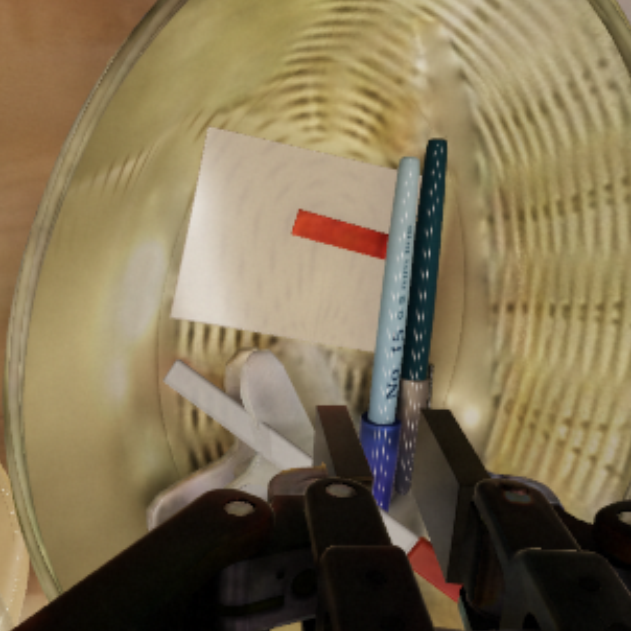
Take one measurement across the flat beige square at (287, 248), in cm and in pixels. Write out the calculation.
Physical size: about 5.8 cm
Opposite edges: (271, 333), (308, 148)
Apparent size = sqrt((308 - 271)^2 + (333 - 148)^2) = 189 px
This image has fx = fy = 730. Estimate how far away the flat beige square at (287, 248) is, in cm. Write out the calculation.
Distance = focal length * physical size / apparent size = 730 * 5.8 / 189 = 22.4 cm
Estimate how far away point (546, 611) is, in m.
0.093
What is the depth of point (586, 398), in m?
0.209
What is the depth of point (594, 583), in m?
0.094
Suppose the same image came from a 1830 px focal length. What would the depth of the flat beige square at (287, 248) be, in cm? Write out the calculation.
Distance = focal length * physical size / apparent size = 1830 * 5.8 / 189 = 56.2 cm
